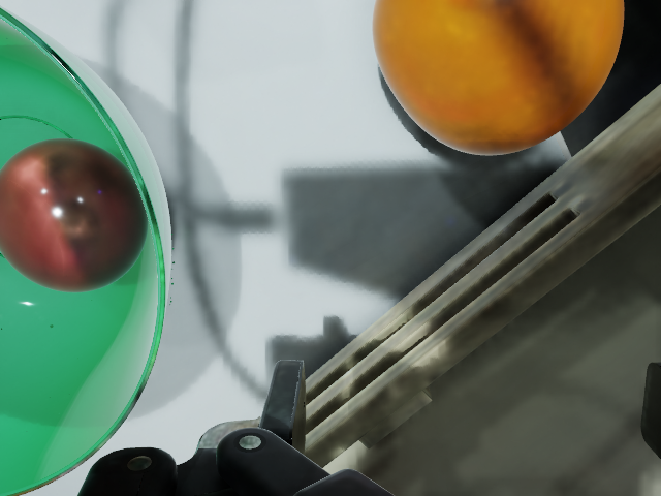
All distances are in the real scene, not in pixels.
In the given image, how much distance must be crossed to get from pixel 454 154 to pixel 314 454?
12.0cm

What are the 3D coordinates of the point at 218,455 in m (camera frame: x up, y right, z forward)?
(-0.037, -0.020, 0.108)

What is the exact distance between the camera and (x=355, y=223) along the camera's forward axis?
0.791ft

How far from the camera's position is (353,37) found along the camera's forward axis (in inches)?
8.66

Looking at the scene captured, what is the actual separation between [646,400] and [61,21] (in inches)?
8.81

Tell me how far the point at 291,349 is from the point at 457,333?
0.09 m

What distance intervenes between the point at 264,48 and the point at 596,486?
232 millimetres

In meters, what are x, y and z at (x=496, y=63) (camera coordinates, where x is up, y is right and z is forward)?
(0.047, 0.042, 0.156)

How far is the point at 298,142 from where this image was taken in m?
0.23

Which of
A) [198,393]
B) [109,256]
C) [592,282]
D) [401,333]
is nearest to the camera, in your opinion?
[109,256]

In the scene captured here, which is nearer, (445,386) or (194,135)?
(194,135)

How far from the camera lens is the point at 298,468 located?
102mm

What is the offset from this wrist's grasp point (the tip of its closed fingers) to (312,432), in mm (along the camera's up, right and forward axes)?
(-30, -43, 45)

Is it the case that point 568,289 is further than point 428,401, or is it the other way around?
point 568,289

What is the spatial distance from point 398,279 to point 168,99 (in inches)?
4.44

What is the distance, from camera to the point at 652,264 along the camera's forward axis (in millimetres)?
238

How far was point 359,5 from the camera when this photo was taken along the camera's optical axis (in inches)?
8.53

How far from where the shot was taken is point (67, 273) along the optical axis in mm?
196

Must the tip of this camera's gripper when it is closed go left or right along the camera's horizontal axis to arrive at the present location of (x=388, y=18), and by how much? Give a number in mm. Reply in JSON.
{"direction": "left", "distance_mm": 21}

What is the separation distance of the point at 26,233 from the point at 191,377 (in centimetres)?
10.2

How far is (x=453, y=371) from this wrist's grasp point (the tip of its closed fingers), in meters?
0.09

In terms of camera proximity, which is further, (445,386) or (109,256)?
(445,386)

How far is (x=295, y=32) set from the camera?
0.722 ft

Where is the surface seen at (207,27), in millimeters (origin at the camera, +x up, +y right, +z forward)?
(80, -45, 220)

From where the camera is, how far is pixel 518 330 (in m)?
0.25

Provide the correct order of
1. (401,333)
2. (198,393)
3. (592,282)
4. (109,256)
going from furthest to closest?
(198,393)
(592,282)
(401,333)
(109,256)

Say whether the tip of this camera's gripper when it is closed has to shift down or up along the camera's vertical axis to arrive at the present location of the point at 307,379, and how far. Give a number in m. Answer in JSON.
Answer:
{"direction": "down", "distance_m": 0.021}
